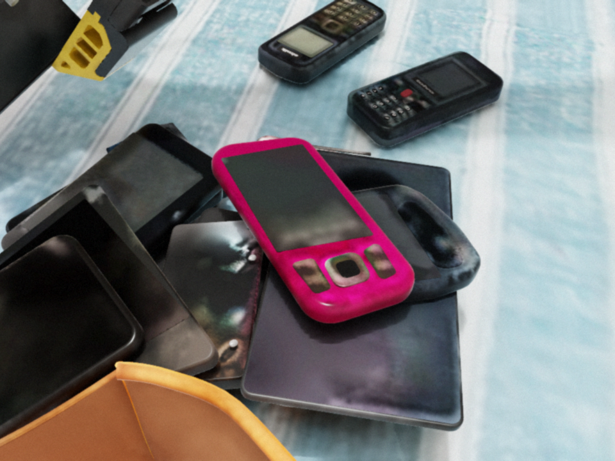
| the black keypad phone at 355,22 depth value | 467 mm |
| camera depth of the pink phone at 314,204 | 289 mm |
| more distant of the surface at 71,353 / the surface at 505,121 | the surface at 505,121 |
